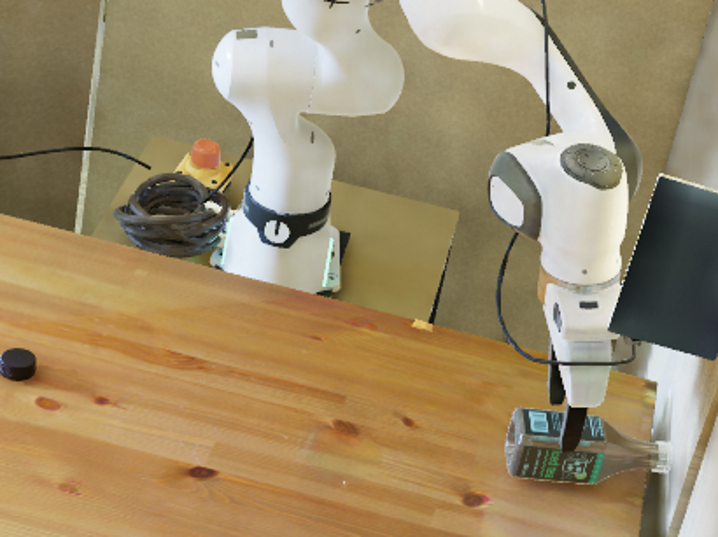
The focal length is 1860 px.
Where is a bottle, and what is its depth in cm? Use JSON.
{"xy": [526, 446], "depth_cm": 209.5}
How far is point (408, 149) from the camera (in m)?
3.04
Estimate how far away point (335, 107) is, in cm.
246.8
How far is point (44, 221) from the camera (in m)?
3.13
